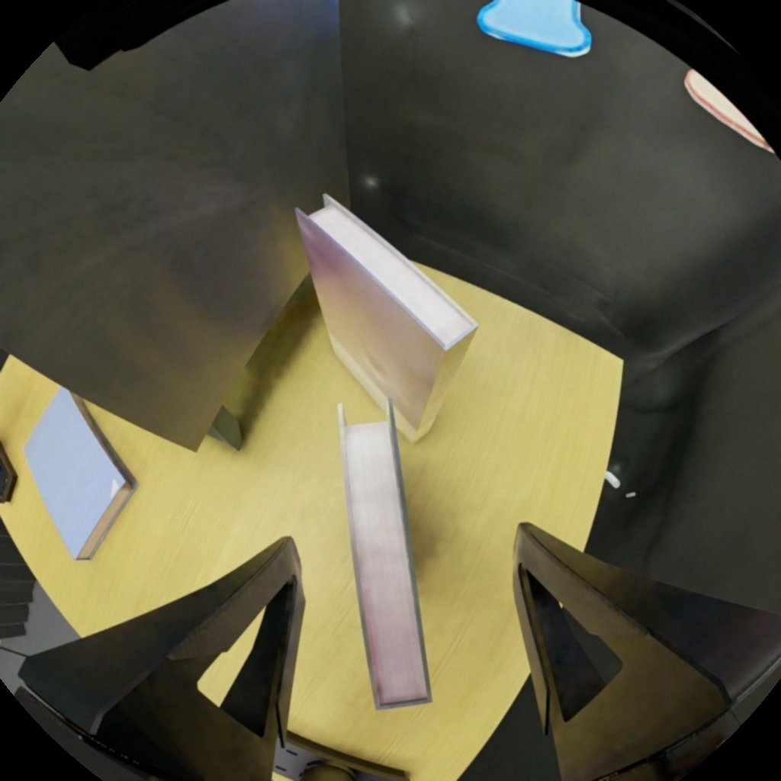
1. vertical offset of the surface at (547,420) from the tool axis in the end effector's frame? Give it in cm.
Down by 8.9cm.
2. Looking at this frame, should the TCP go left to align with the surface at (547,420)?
No.
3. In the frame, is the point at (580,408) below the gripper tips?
No.
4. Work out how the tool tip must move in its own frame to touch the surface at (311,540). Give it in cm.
Left by 9.4cm, down by 19.5cm and forward by 20.9cm.
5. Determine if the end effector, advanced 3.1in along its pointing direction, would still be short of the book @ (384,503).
No.
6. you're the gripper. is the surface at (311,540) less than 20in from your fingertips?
Yes.
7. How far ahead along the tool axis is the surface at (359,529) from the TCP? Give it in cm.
4.6cm.
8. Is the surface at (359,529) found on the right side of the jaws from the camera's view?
No.
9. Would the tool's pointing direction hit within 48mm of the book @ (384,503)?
Yes.
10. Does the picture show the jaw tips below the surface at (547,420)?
Yes.
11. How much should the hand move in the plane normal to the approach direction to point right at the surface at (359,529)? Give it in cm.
Left by 1.8cm and down by 3.1cm.
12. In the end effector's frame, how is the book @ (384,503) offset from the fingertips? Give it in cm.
Left by 0.7cm, down by 2.2cm and forward by 5.4cm.
